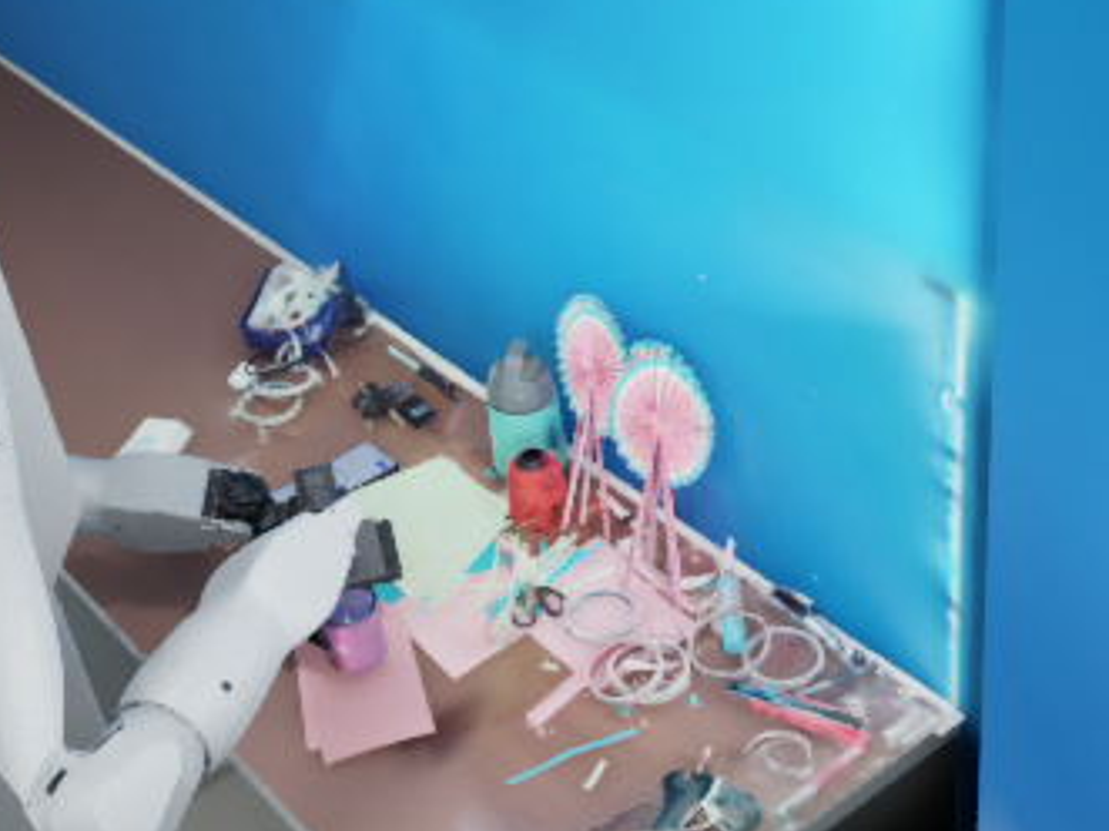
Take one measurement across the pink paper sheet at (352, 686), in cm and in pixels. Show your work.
Real size ~ 12.5 cm
Edge pixels: (312, 697), (418, 669)
Apparent size = sqrt((418 - 312)**2 + (697 - 669)**2) = 110 px
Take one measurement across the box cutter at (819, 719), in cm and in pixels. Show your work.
Real size ~ 17.0 cm
Edge pixels: (729, 683), (870, 740)
Apparent size = sqrt((870 - 729)**2 + (740 - 683)**2) = 152 px
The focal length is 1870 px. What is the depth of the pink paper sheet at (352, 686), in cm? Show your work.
Depth = focal length * real size / apparent size = 1870 * 12.5 / 110 = 212.5 cm
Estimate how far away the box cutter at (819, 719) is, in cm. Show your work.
Depth = focal length * real size / apparent size = 1870 * 17.0 / 152 = 209.1 cm
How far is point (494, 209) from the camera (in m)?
2.309
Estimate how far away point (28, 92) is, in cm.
350.8
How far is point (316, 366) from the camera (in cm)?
266.5
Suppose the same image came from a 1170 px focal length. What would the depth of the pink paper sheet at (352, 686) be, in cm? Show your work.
Depth = focal length * real size / apparent size = 1170 * 12.5 / 110 = 133.0 cm
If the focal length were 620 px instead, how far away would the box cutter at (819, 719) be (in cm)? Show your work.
Depth = focal length * real size / apparent size = 620 * 17.0 / 152 = 69.3 cm
